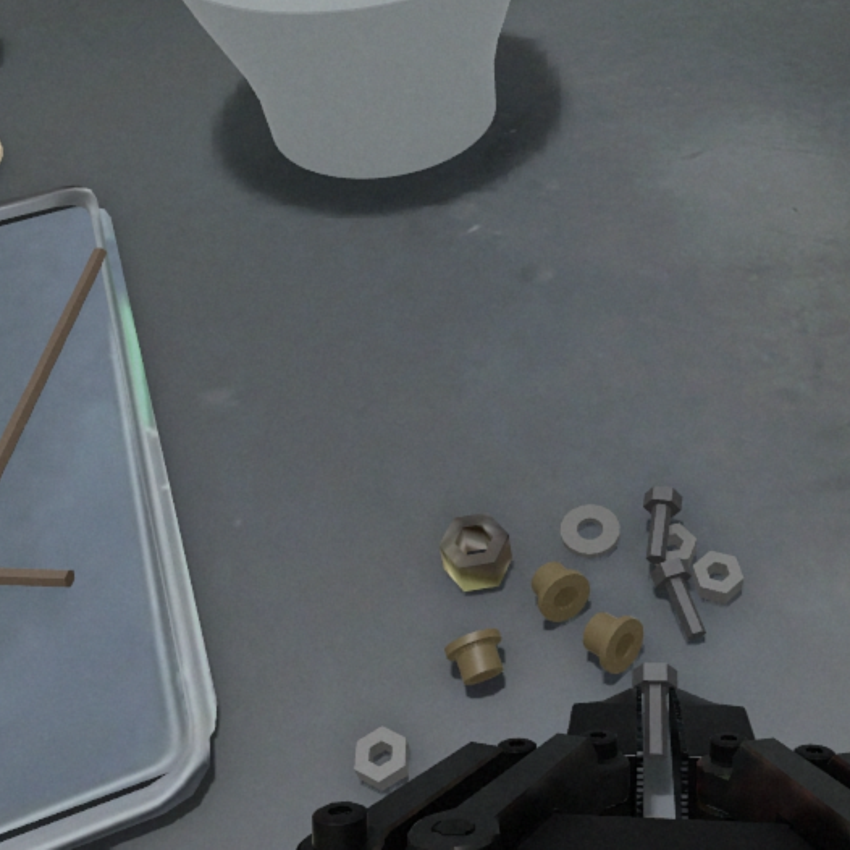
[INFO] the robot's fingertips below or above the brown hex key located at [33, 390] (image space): below
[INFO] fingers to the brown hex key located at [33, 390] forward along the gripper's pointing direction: 2.8 in
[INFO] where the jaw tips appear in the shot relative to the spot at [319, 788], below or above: above
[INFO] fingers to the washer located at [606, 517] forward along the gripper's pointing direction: 1.8 in
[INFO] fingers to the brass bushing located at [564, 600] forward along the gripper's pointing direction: 1.0 in
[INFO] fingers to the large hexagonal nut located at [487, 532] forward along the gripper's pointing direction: 1.3 in
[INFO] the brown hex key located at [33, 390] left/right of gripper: left
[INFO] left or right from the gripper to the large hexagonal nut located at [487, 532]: left
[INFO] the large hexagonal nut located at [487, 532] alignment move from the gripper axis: left 1.7 in, up 1.3 in
